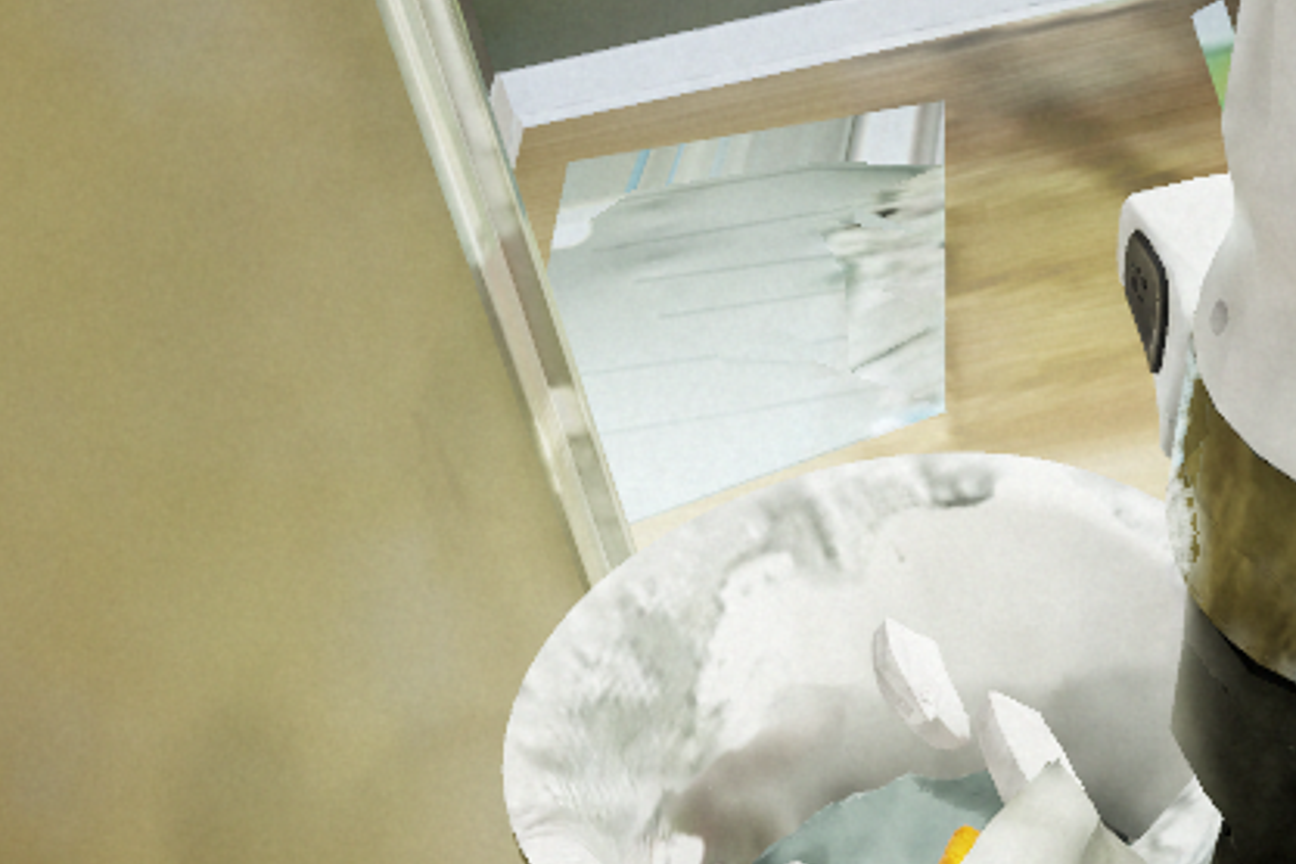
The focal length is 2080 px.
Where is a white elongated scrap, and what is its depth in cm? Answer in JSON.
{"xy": [930, 716], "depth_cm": 74.9}
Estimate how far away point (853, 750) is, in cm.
91.6
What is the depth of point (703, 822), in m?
0.882
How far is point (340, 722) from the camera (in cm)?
118.4
